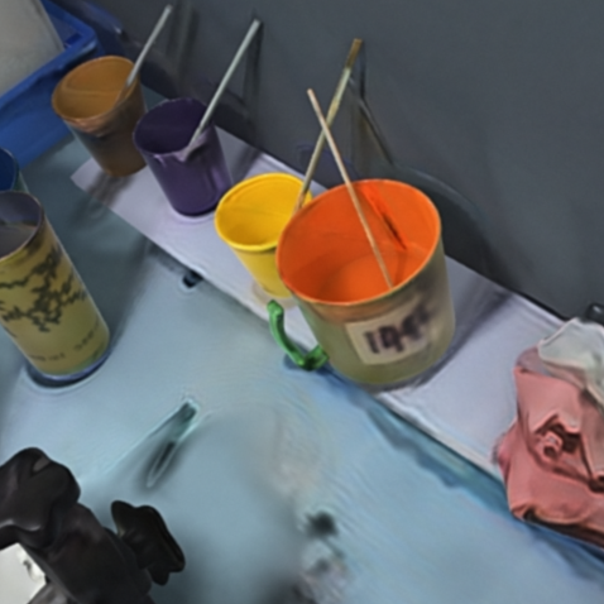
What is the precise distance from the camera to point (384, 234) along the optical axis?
0.86 m

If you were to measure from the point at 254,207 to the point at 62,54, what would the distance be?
22.7 cm

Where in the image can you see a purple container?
[197, 163]

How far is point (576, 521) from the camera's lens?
0.72m

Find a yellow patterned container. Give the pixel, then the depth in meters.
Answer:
(13, 259), 0.813 meters

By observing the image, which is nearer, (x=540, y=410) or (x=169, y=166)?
(x=540, y=410)

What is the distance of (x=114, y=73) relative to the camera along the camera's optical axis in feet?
3.33

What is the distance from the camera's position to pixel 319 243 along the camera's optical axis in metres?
0.85

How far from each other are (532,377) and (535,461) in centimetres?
5.0

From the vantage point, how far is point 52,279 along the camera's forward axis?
842 millimetres

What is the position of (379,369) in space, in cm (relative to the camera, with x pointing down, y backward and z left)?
(4.1, -82.2, -4.7)

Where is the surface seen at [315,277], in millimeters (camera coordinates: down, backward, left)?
(-16, -857, -8)

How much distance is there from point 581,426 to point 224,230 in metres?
0.27

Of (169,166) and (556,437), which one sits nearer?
(556,437)

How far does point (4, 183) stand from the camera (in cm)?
96.8

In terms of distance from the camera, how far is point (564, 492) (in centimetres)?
73.1

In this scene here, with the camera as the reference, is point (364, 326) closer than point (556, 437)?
No

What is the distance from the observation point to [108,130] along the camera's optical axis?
981 millimetres

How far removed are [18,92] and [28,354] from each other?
225 mm
